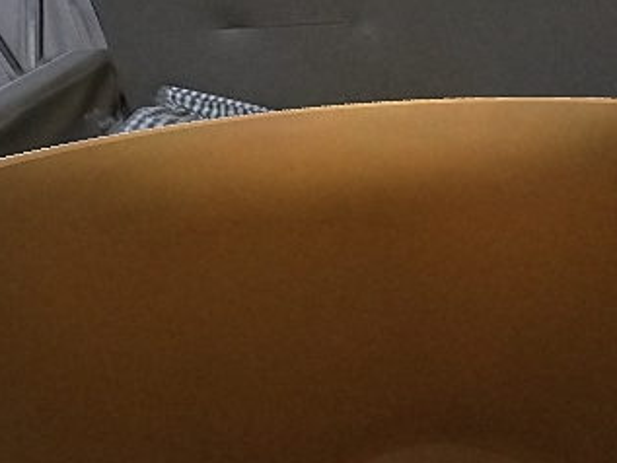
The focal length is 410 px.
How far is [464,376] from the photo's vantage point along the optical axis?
0.092 metres

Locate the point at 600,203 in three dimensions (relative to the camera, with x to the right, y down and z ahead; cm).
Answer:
(5.1, -0.6, 6.0)

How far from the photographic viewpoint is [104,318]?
0.195ft

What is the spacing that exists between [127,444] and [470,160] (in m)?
0.070

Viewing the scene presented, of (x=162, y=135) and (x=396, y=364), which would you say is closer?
(x=162, y=135)

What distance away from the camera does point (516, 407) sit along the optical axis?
0.085 meters

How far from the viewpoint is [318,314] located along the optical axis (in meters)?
0.088

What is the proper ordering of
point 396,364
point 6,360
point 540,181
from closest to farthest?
point 6,360 → point 540,181 → point 396,364

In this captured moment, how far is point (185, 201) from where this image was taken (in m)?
0.071

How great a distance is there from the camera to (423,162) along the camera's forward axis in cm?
8.0

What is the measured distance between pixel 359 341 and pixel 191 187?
4.7 centimetres

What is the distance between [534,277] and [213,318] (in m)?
0.061

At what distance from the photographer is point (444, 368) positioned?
0.093m

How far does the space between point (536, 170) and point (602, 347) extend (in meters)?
0.037

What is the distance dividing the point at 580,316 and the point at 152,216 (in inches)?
2.97

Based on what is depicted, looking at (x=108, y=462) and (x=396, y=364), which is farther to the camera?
(x=396, y=364)

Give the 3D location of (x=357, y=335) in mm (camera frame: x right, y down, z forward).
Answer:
(12, 24, 92)

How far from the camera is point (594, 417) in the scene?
0.066m

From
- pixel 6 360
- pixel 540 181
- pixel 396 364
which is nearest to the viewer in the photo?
pixel 6 360

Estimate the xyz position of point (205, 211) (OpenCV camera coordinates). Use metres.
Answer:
(-0.014, -0.003, 0.073)

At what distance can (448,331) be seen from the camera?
90 millimetres

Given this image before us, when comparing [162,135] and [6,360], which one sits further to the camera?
[162,135]

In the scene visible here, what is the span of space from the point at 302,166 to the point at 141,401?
0.148ft
